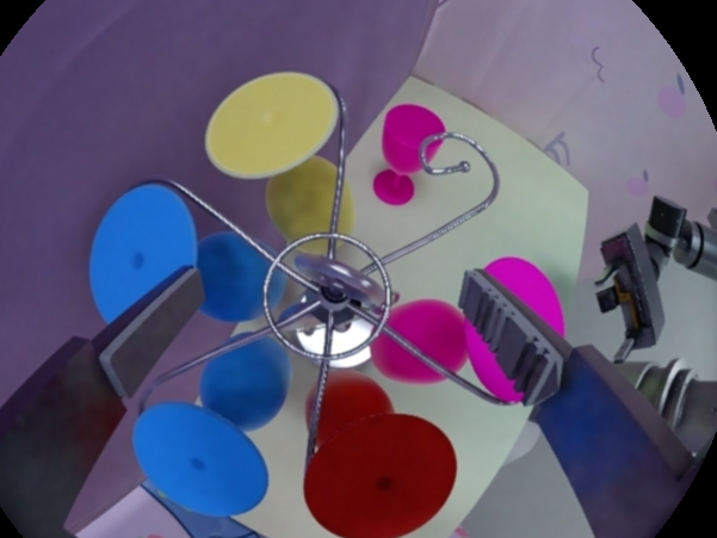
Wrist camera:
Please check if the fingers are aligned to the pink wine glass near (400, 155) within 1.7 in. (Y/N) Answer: N
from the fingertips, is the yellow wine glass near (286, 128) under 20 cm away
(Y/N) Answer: Y
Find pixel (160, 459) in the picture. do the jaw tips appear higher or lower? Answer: higher
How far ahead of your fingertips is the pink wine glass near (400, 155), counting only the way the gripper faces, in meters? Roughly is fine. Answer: about 0.29 m
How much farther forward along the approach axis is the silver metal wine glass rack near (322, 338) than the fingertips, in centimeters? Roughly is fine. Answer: about 26 cm
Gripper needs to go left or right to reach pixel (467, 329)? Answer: right
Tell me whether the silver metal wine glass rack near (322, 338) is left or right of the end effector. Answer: left
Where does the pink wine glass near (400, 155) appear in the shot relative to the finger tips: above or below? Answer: above
